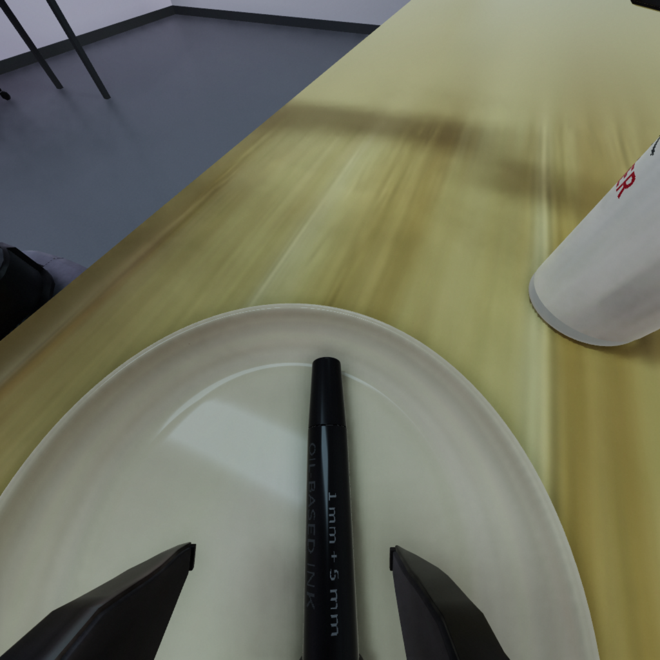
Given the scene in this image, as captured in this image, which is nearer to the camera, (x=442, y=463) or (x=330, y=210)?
(x=442, y=463)

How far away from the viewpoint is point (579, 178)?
0.742 feet

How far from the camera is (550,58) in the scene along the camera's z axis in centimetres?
37.6

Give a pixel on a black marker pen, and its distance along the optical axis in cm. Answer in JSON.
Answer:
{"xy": [330, 631], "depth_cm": 7.5}

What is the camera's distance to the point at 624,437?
0.121m

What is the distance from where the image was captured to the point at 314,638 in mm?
76

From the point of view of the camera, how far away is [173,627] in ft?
0.293

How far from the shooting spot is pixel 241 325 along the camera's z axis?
0.447ft

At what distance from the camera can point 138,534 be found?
0.102m

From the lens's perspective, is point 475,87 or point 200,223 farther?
point 475,87

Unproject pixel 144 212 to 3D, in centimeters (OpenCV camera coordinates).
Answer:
(-103.2, -65.3, 147.6)

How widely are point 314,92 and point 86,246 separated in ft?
5.198

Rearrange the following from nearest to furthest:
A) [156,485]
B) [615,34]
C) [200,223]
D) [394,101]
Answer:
[156,485], [200,223], [394,101], [615,34]

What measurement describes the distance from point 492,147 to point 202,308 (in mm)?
299

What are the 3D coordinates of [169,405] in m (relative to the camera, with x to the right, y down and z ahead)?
(-0.077, 0.036, 0.127)

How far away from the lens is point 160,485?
0.364 feet

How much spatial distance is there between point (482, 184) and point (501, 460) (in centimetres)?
22.0

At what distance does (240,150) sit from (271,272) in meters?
0.167
